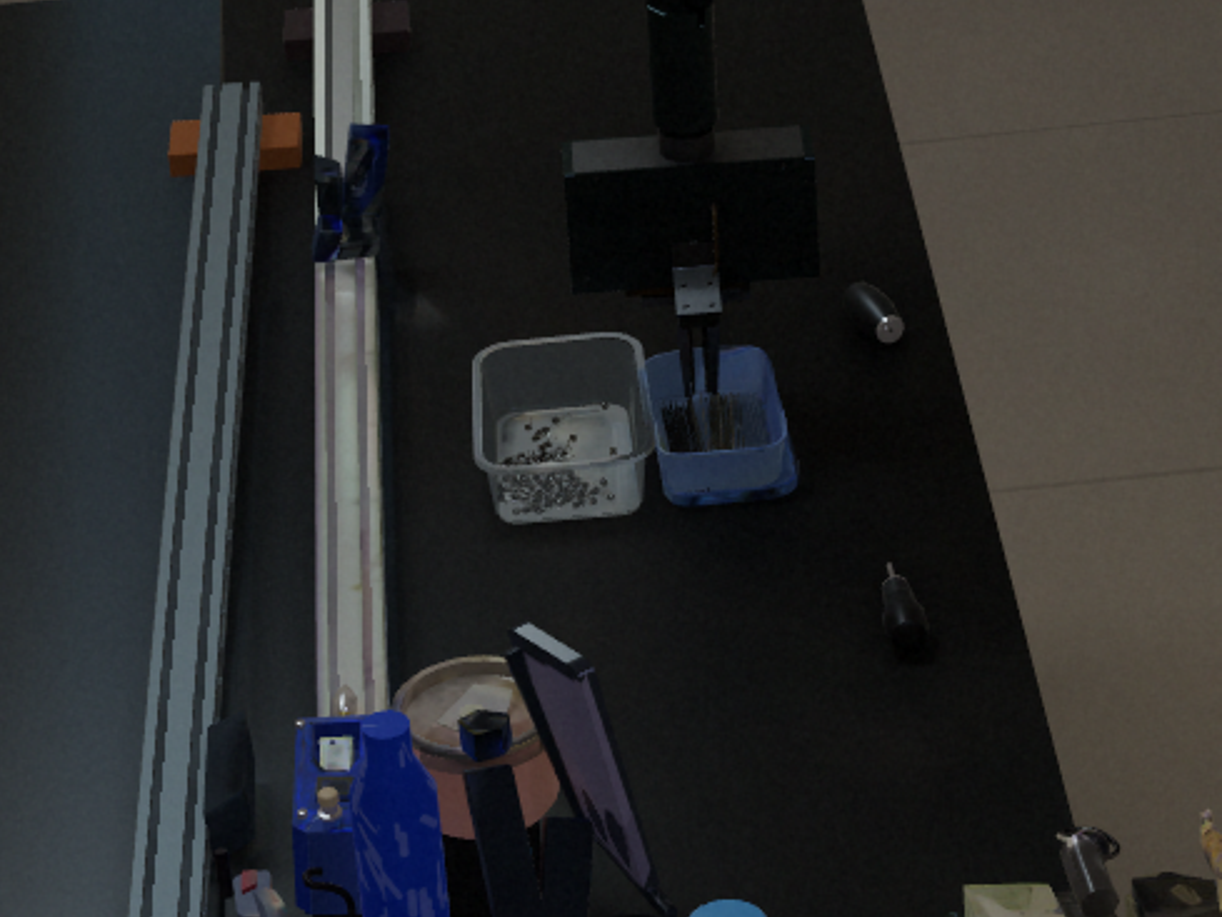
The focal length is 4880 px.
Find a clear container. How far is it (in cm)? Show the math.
Pixel: (581, 371)
Opposite edges: (472, 435), (651, 420)
Apparent size = sqrt((651 - 472)^2 + (435 - 420)^2) = 180 px
Actual size ≈ 10.8 cm
Depth = focal length * actual size / apparent size = 4880 * 10.8 / 180 = 292.8 cm
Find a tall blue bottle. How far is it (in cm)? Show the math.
Pixel: (406, 803)
Opposite edges: (352, 834), (439, 824)
Apparent size = sqrt((439 - 352)^2 + (834 - 824)^2) = 88 px
Actual size ≈ 4.3 cm
Depth = focal length * actual size / apparent size = 4880 * 4.3 / 88 = 238.5 cm
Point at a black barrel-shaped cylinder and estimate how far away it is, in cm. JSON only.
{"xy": [863, 311], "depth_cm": 308.3}
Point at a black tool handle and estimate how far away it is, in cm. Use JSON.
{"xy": [900, 603], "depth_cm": 279.0}
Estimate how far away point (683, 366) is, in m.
2.999
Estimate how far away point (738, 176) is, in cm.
292.2
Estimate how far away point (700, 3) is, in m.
2.883
